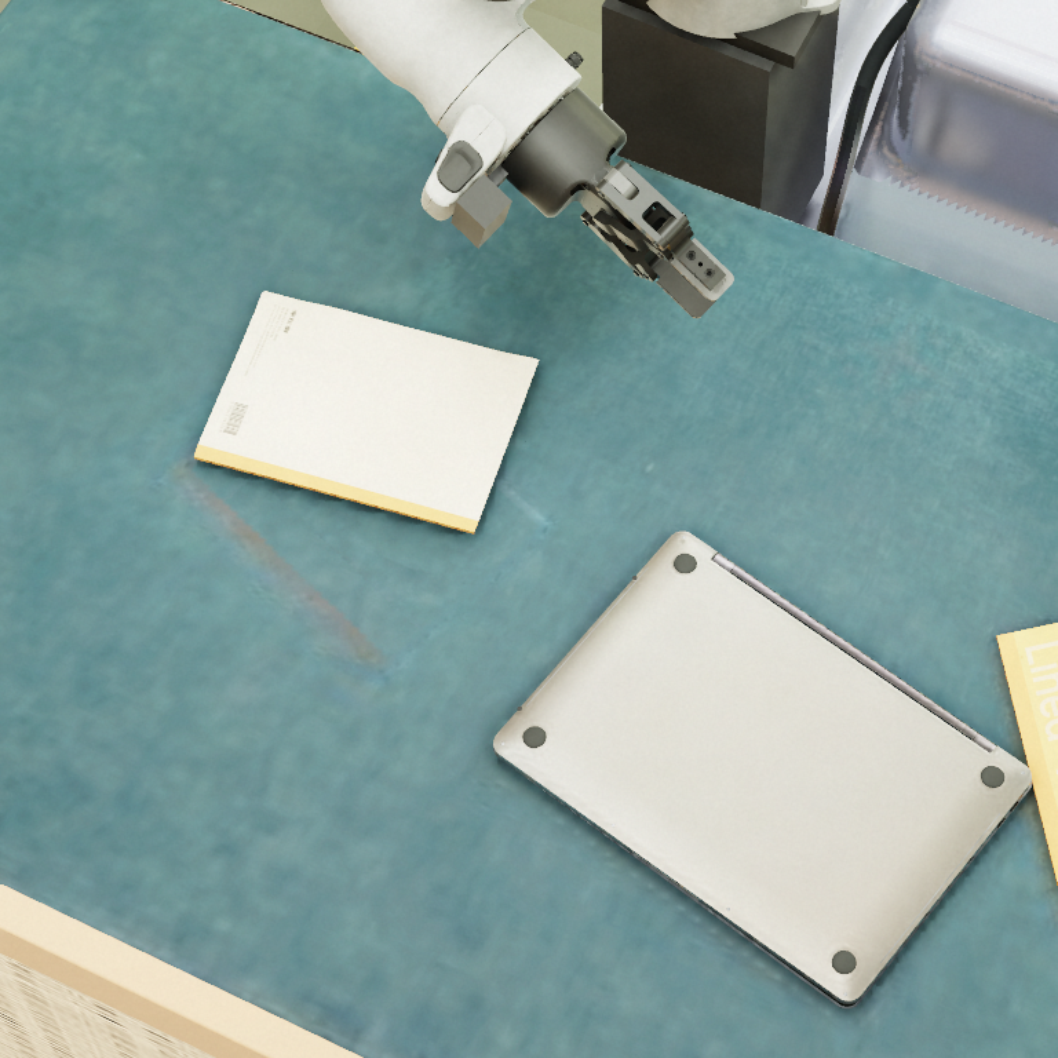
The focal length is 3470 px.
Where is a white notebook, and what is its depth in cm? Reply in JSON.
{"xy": [320, 368], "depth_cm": 247.7}
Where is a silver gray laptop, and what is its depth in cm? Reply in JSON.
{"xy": [693, 653], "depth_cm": 236.0}
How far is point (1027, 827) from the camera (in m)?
2.313
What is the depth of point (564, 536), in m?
2.421
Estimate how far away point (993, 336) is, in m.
2.488
